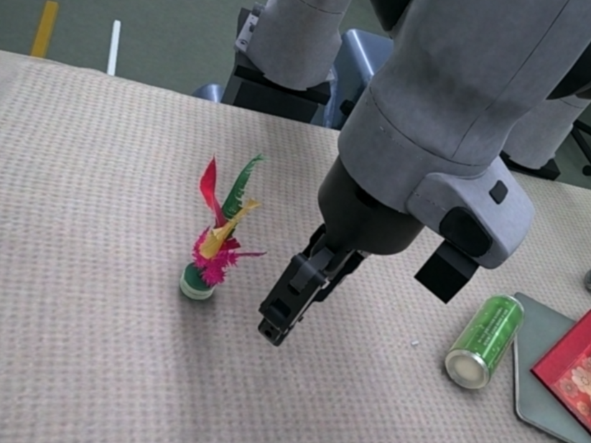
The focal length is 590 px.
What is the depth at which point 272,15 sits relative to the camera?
95.3cm

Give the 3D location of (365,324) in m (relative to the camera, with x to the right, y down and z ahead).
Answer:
(0.085, 0.126, 0.728)

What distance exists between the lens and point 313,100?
102.8 cm

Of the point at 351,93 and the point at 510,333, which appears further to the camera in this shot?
the point at 351,93

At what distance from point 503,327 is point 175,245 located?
1.354 ft

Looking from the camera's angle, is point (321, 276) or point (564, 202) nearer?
point (321, 276)

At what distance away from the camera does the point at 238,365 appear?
0.62 metres

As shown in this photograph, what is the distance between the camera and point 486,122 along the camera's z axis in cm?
31.2

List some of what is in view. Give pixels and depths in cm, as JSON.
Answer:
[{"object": "colorful decorative toy", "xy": [205, 274], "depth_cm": 62.8}, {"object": "green drink can", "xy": [475, 347], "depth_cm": 69.4}]

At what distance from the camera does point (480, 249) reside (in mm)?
341

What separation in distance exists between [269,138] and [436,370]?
1.363 feet

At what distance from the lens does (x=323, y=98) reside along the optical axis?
40.39 inches

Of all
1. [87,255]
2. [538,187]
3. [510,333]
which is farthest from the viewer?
[538,187]

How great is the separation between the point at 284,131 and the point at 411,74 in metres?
0.63

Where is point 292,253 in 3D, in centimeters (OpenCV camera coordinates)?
(-0.4, 4.1, 76.1)

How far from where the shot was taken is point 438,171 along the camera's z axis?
33.1 cm

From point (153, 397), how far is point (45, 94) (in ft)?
1.45

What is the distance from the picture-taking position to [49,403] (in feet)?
1.71
